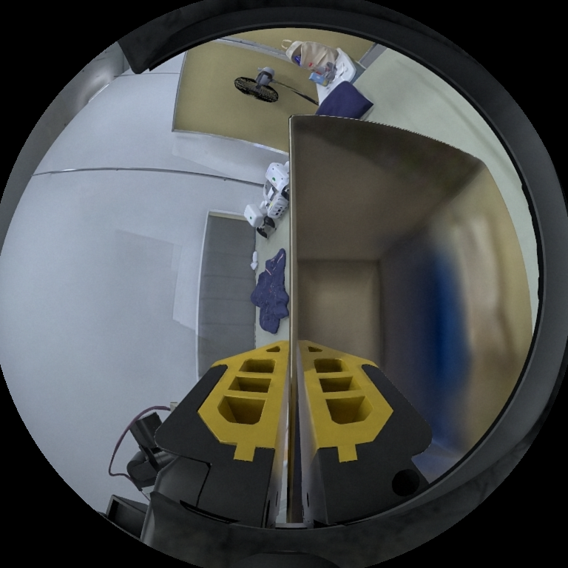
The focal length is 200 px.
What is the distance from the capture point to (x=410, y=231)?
0.662ft

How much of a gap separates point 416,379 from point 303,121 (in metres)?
0.259

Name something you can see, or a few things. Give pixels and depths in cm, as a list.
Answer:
- navy shirt [263,293]: 103.0 cm

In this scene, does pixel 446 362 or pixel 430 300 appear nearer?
pixel 446 362

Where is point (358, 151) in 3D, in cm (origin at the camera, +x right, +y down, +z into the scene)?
(4.8, -8.6, 10.7)

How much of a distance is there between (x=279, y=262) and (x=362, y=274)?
0.660 metres

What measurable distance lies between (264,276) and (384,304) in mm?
856

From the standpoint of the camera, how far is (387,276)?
0.891 ft

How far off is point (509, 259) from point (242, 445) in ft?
0.559

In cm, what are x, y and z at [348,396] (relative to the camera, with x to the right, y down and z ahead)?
(1.7, 2.9, 4.5)

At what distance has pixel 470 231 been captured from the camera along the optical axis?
111 millimetres

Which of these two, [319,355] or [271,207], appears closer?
[319,355]

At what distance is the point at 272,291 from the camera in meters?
0.970

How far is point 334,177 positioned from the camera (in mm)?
135

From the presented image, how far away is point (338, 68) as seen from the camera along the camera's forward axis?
29.95 inches

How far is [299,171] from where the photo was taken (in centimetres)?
12.9

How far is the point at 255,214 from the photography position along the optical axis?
1104 mm

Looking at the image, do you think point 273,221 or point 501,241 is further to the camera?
point 273,221
